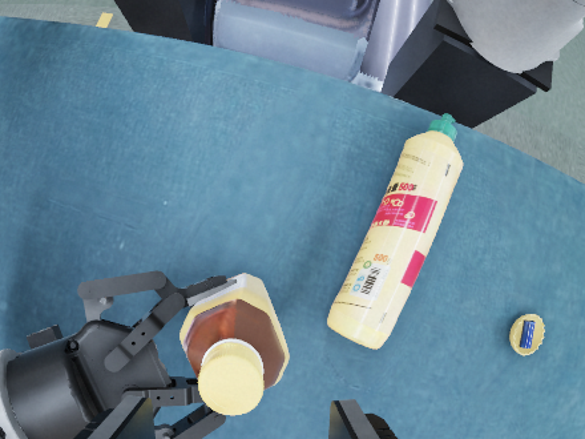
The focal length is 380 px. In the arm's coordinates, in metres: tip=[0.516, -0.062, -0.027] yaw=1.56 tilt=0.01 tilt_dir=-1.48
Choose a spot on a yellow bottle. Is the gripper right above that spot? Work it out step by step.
Yellow bottle: pixel (414, 218)
Going straight down, the gripper lands at: (247, 377)
Offset right in the picture ≈ 0.133 m
Offset up in the picture ≈ 0.074 m
Picture right, in the arm's axes = (cos(yaw), sin(yaw)) = (cos(1.56), sin(1.56)) = (0.011, 1.000)
Picture up, in the arm's axes = (-sin(yaw), cos(yaw)) = (-1.000, 0.011)
Move = offset right × picture right + offset up × picture up = 0.133 × (0.011, 1.000) + 0.074 × (-1.000, 0.011) = (-0.073, 0.134) m
New position = tip + move = (0.516, -0.062) + (-0.073, 0.134) = (0.443, 0.072) m
Length of the move = √((-0.073)² + 0.134²) = 0.153 m
Lined up (within 0.02 m)? 0.153 ≥ 0.02, so no
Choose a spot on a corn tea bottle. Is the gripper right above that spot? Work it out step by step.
Corn tea bottle: pixel (233, 319)
Going straight down, the gripper lands at: (247, 377)
Offset right in the picture ≈ -0.009 m
Offset up in the picture ≈ 0.017 m
Picture right, in the arm's axes = (cos(yaw), sin(yaw)) = (cos(1.56), sin(1.56)) = (0.011, 1.000)
Picture up, in the arm's axes = (-sin(yaw), cos(yaw)) = (-1.000, 0.011)
Move = offset right × picture right + offset up × picture up = -0.009 × (0.011, 1.000) + 0.017 × (-1.000, 0.011) = (-0.017, -0.009) m
New position = tip + move = (0.516, -0.062) + (-0.017, -0.009) = (0.499, -0.071) m
Length of the move = √((-0.017)² + (-0.009)²) = 0.019 m
Lined up (within 0.02 m)? 0.019 < 0.02, so yes
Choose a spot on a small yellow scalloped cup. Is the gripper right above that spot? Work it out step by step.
Small yellow scalloped cup: pixel (536, 335)
Going straight down, the gripper lands at: (247, 377)
Offset right in the picture ≈ 0.317 m
Offset up in the picture ≈ -0.057 m (measured parallel to the ground, though from here the point appears above the landing spot)
Picture right, in the arm's axes = (cos(yaw), sin(yaw)) = (cos(1.56), sin(1.56)) = (0.011, 1.000)
Picture up, in the arm's axes = (-sin(yaw), cos(yaw)) = (-1.000, 0.011)
Move = offset right × picture right + offset up × picture up = 0.317 × (0.011, 1.000) + (-0.057) × (-1.000, 0.011) = (0.060, 0.316) m
New position = tip + move = (0.516, -0.062) + (0.060, 0.316) = (0.576, 0.254) m
Length of the move = √(0.060² + 0.316²) = 0.322 m
Lined up (within 0.02 m)? 0.322 ≥ 0.02, so no
